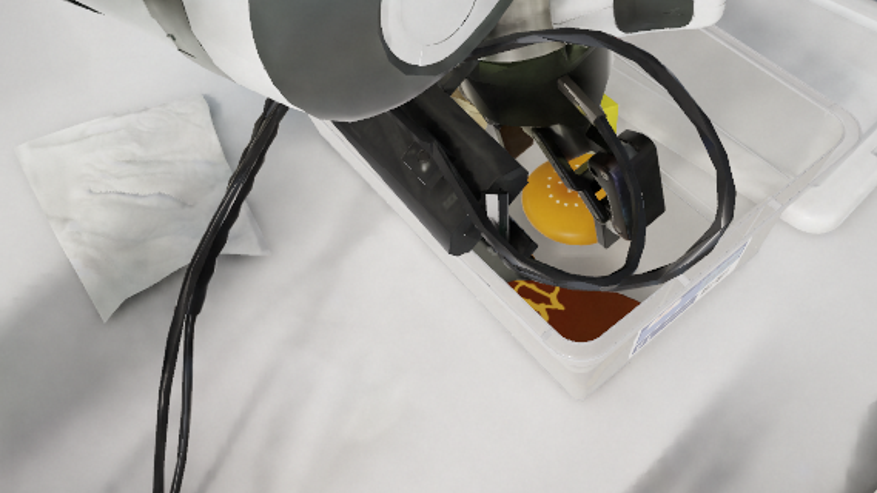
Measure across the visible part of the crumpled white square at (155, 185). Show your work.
Physical size ≈ 12.7 cm
Edges: (55, 236), (223, 152)
Size in pixels = √((223 - 55)² + (236 - 152)²) = 188 px
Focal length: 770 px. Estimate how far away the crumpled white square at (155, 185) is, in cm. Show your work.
Depth = focal length · physical size / size in pixels = 770 · 12.7 / 188 = 52.0 cm
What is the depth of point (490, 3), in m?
0.230
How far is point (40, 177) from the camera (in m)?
0.559
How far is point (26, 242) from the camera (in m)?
0.538
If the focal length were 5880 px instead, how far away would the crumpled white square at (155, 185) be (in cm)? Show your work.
Depth = focal length · physical size / size in pixels = 5880 · 12.7 / 188 = 397.2 cm
